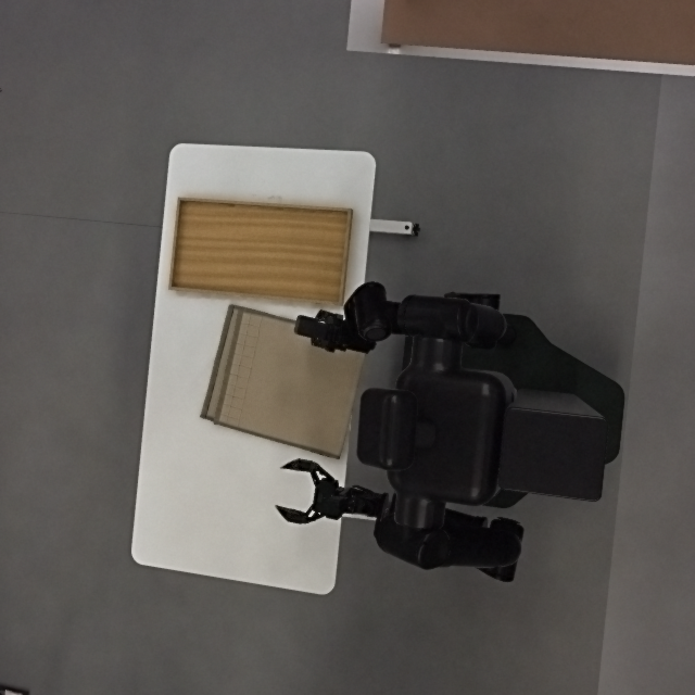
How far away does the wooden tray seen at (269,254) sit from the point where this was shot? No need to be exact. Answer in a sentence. I'd say 2.3 meters.
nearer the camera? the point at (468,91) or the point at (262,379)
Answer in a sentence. The closer one is the point at (262,379).
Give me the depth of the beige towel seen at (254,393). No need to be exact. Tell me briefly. About 2.3 meters from the camera.
